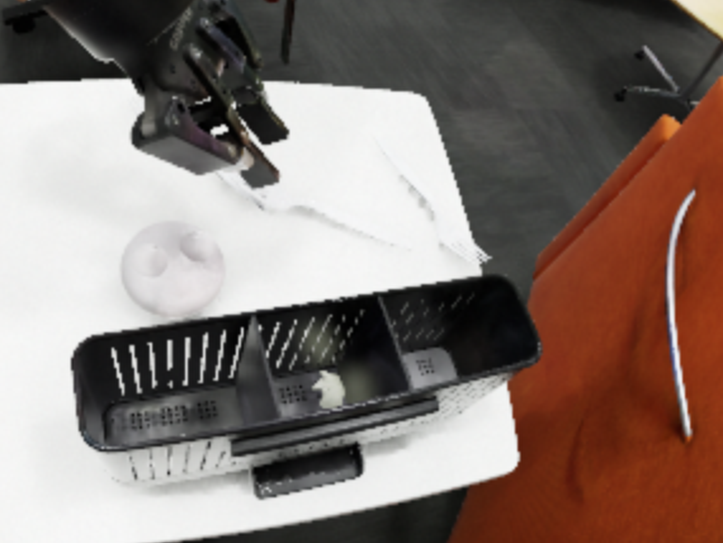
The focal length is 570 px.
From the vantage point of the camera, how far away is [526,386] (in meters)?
0.927

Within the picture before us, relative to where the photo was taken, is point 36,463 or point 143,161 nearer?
point 36,463

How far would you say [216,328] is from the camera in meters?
0.287

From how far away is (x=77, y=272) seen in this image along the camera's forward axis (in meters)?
0.384

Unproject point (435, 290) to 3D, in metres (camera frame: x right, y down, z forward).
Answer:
(0.043, 0.011, 0.336)

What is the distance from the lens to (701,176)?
26.29 inches

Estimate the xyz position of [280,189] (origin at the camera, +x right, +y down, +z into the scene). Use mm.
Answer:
(-66, -69, 471)

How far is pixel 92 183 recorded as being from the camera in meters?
0.426

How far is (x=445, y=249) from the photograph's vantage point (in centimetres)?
49.5

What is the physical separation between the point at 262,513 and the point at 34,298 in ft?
0.739

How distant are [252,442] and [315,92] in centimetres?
38.4

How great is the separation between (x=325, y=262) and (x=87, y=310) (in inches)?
7.37

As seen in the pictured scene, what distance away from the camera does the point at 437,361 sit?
0.418 m

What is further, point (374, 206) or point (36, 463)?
point (374, 206)

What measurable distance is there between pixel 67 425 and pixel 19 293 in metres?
0.110

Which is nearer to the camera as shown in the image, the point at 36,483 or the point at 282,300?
the point at 36,483

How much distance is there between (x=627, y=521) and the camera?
0.495 meters
